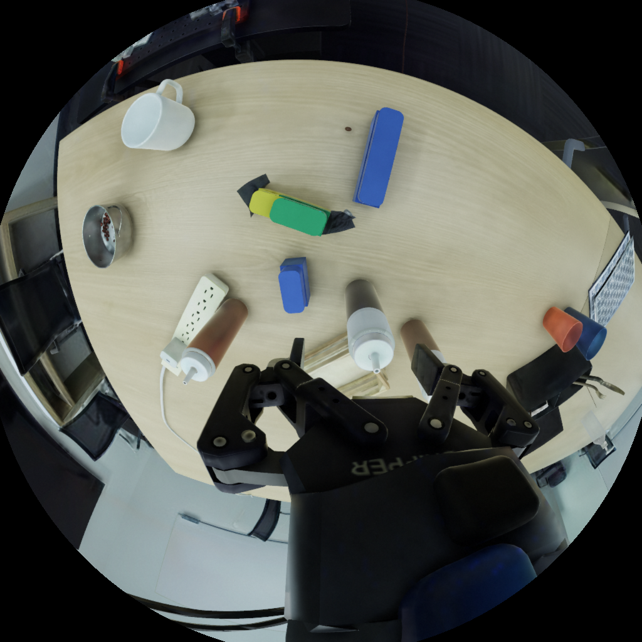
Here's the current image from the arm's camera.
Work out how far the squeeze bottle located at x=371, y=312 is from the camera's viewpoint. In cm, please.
24.5 cm
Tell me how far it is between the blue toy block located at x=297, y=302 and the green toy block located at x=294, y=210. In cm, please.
11.9 cm
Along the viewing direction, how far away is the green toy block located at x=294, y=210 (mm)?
223 mm
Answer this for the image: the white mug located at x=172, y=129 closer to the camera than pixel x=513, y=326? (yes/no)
Yes
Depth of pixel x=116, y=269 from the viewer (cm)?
34.2 cm
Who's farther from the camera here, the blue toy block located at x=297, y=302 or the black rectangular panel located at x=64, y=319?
The black rectangular panel
